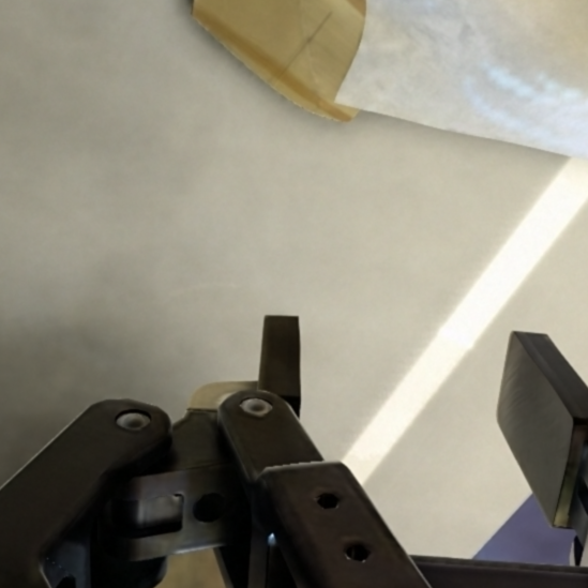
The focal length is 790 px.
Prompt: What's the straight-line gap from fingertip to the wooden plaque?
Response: Approx. 113 mm.

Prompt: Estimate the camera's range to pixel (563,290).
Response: Approx. 282 mm.

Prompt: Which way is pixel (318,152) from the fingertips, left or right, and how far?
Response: Left 12 mm.

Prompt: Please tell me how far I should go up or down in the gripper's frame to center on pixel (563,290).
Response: Down 26 mm.

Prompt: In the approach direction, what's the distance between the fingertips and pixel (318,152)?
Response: Approx. 104 mm.

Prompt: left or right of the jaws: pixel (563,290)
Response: Right.

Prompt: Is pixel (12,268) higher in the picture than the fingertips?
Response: Yes.

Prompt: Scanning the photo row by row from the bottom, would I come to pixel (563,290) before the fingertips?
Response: No.

